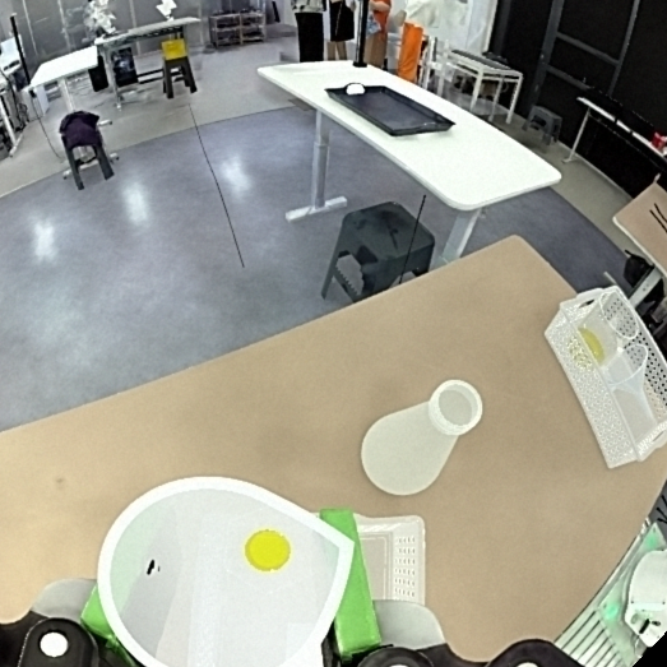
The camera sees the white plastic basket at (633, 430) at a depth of 46 cm.
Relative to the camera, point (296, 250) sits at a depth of 184 cm.
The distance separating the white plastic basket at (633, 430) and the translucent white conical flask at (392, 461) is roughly 49 cm.
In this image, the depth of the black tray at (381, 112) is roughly 103 cm.
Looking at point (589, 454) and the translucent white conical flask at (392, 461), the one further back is point (589, 454).
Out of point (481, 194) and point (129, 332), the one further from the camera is point (129, 332).
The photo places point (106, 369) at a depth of 133 cm.
